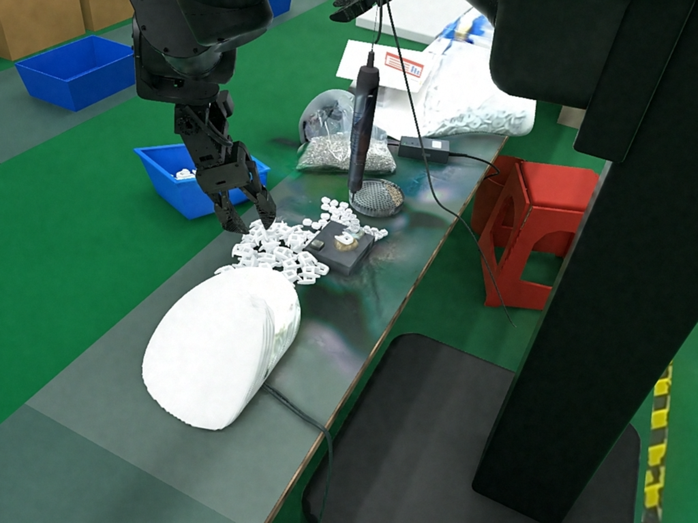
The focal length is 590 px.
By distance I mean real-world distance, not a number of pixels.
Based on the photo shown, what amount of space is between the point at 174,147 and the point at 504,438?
82.5cm

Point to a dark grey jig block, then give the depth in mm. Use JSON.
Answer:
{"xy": [322, 250], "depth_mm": 1023}

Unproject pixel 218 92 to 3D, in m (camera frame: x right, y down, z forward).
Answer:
(-0.181, -0.234, 0.815)

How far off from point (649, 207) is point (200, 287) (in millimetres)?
621

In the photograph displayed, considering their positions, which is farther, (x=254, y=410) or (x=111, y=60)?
(x=111, y=60)

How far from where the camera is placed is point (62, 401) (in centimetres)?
76.9

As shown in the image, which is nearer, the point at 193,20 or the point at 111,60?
the point at 193,20

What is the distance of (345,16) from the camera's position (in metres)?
1.23

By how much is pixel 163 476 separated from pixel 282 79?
1.18m

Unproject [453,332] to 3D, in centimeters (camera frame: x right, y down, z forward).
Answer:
(34.9, 23.8, 196.2)

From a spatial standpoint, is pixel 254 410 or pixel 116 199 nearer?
pixel 254 410

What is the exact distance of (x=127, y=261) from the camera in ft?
3.24

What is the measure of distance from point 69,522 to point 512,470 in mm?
770

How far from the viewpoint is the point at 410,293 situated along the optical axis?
1004mm

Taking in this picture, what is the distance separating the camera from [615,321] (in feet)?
2.70

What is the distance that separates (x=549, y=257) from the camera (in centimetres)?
232.9

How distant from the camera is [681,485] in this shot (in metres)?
1.60

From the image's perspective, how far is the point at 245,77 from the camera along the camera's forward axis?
1.59 m
